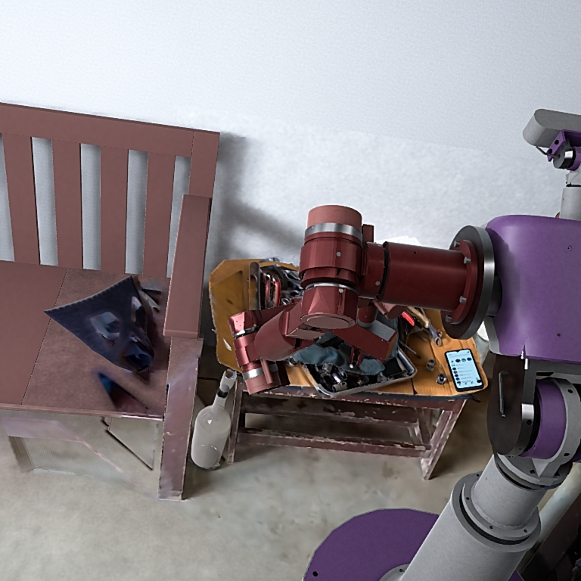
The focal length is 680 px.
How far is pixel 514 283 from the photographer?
3.245 feet

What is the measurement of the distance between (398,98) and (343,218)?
1.01m

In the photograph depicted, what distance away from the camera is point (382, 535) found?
1609 millimetres

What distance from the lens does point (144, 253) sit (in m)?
2.11

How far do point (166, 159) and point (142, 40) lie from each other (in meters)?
0.32

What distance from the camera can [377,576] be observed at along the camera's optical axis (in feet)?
5.01

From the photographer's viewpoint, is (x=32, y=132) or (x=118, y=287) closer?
(x=32, y=132)

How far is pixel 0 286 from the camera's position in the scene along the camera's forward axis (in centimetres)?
201.7

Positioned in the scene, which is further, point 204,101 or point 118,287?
point 118,287

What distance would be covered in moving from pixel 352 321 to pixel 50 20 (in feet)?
4.17

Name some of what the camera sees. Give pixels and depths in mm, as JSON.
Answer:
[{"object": "translucent bottle", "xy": [219, 430], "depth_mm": 1926}, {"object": "black smartphone", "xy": [464, 365], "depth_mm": 1945}]

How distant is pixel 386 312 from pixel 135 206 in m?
0.96

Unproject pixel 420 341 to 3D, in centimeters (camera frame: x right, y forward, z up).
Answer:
(39.3, 205.1, -15.4)

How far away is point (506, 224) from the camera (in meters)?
1.00

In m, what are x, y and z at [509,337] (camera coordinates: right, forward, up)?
(0.326, 1.015, -0.069)

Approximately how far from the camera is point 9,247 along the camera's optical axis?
2.18m

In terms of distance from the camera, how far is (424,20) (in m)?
1.76

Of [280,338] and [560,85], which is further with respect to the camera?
[560,85]
